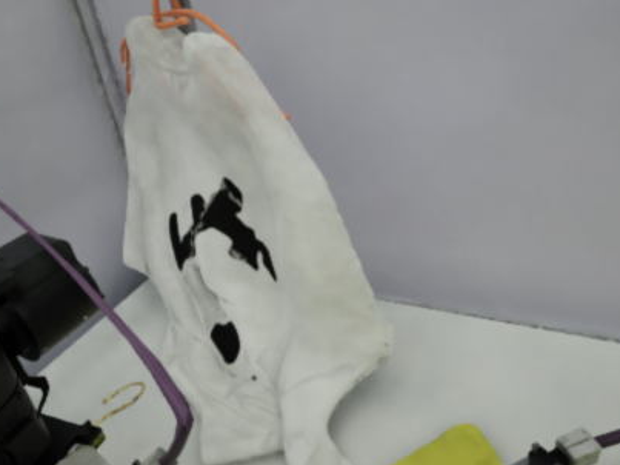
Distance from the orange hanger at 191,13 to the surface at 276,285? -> Approximately 31 cm.
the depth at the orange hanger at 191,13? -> The camera is 60 cm from the orange hanger at 191,13.
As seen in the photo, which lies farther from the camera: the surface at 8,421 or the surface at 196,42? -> The surface at 196,42 is further away.
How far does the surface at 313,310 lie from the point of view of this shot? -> The depth is 59 cm.
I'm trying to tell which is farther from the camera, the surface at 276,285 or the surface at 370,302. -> That would be the surface at 276,285.
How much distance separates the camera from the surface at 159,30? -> It's about 63 cm away.
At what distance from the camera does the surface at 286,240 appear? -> I'd estimate 55 cm.
